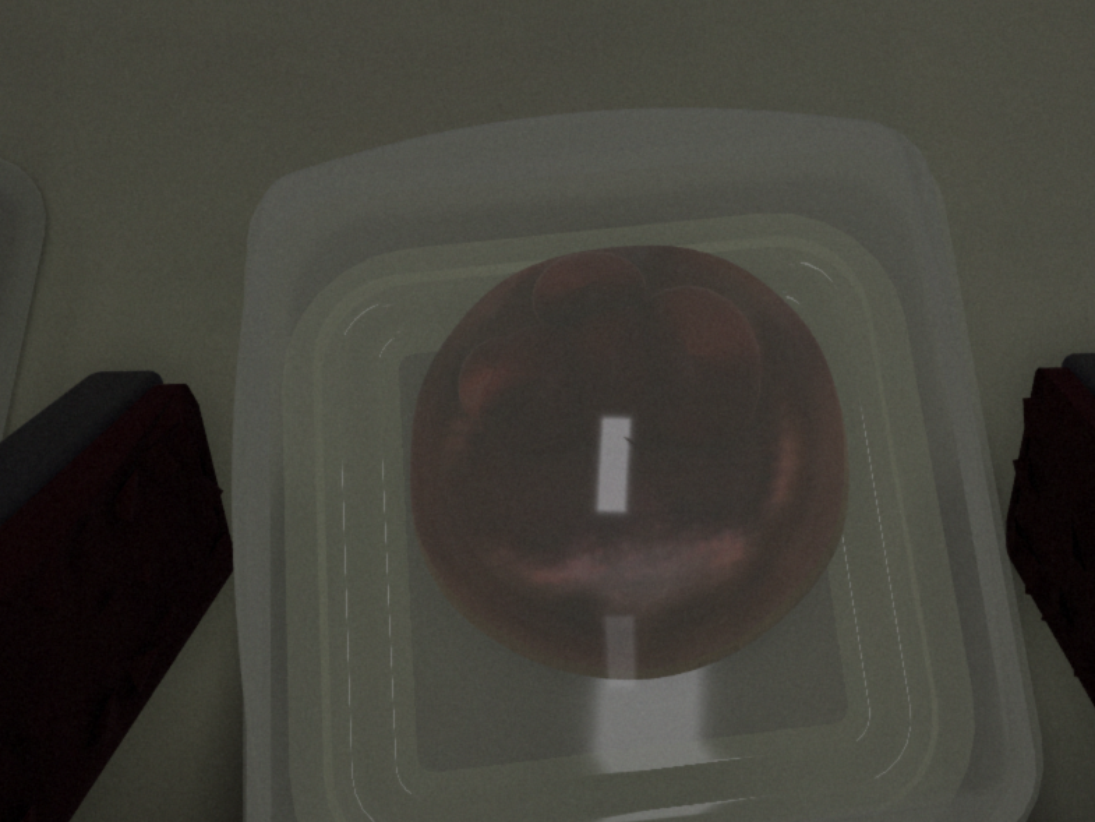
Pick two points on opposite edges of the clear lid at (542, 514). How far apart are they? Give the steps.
Physical size ≈ 5.1 cm
Endpoints: (233, 549), (991, 464)
Apparent size = √((991 − 233)² + (549 − 464)²) = 763 px
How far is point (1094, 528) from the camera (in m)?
0.061
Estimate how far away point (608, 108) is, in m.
0.115
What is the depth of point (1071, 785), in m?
0.098
